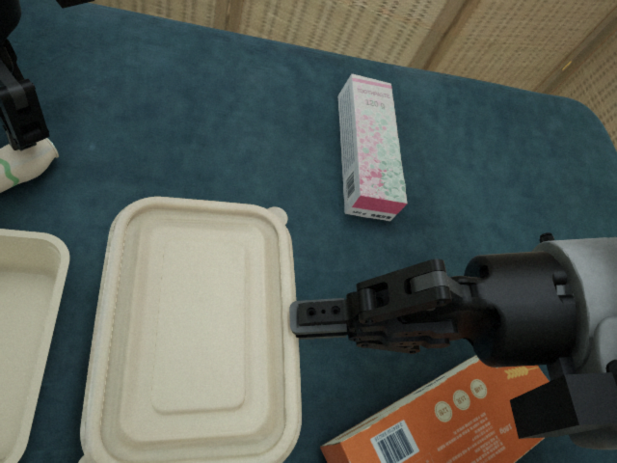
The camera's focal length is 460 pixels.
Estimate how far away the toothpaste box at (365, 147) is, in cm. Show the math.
Actual size ≈ 7.1 cm
Opposite edges: (341, 149), (398, 145)
Apparent size = sqrt((398 - 341)^2 + (149 - 145)^2) = 57 px
Distance = focal length * actual size / apparent size = 460 * 7.1 / 57 = 57.3 cm
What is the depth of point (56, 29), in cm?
54.7
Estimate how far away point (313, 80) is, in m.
0.64
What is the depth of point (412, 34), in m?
1.07
